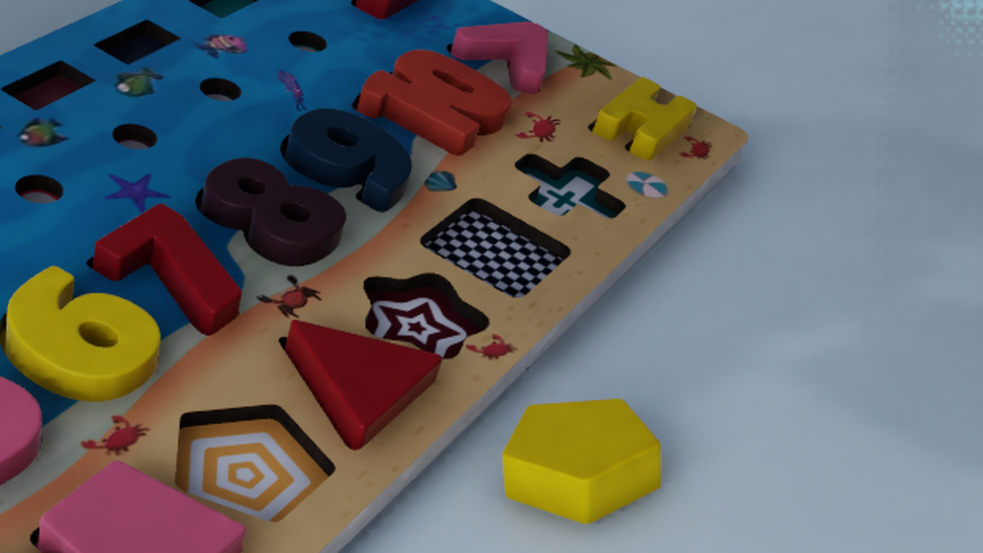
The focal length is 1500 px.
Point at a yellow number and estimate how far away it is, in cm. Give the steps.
Location: (107, 363)
Edges: (8, 307), (151, 375)
Size in the image = sqrt((151 - 8)^2 + (375 - 307)^2) = 158 px
Actual size: about 3.6 cm
Depth = focal length * actual size / size in the image = 1500 * 3.6 / 158 = 34.2 cm
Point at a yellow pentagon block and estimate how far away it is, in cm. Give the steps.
Location: (615, 462)
Edges: (502, 468), (661, 457)
Size in the image = sqrt((661 - 502)^2 + (468 - 457)^2) = 159 px
Actual size: about 3.5 cm
Depth = focal length * actual size / size in the image = 1500 * 3.5 / 159 = 33.0 cm
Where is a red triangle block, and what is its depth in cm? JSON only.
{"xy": [359, 411], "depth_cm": 34.1}
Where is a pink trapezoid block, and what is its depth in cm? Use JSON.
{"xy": [101, 533], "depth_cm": 30.0}
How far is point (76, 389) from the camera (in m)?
0.33
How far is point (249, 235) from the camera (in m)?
0.39
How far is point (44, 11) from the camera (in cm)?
75.3
